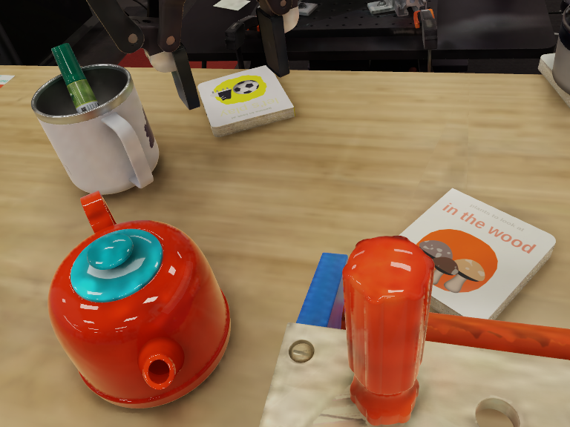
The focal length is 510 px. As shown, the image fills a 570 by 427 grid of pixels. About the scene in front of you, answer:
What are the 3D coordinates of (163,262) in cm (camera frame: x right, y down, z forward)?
(-7.3, 3.0, 30.5)

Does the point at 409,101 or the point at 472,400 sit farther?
the point at 409,101

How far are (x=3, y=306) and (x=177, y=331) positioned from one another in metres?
0.197

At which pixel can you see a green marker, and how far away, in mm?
(85,98), 465 mm

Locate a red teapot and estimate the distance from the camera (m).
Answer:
(143, 359), 0.259 m

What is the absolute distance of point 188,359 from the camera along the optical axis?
1.031 ft

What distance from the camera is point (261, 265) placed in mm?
405

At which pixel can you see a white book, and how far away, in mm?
(230, 113), 543 mm

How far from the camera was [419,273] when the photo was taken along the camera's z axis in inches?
5.30

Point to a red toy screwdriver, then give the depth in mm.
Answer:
[392,367], 155 mm

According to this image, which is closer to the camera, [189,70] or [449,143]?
[189,70]

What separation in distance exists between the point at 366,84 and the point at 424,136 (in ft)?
0.385

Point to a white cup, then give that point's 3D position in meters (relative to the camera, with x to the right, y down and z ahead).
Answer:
(113, 142), at (-0.151, -0.062, 0.448)

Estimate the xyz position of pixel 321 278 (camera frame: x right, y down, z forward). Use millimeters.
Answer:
(19, 34, 265)

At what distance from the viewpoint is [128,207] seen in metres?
0.476

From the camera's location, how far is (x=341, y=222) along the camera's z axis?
16.84 inches

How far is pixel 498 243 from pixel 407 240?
259 mm

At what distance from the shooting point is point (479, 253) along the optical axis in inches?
14.48

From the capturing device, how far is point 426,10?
2.395 feet

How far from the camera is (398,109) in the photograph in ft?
1.751

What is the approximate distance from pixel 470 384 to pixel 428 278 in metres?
0.081

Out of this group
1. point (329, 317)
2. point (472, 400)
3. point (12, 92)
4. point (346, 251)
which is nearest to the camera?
point (472, 400)
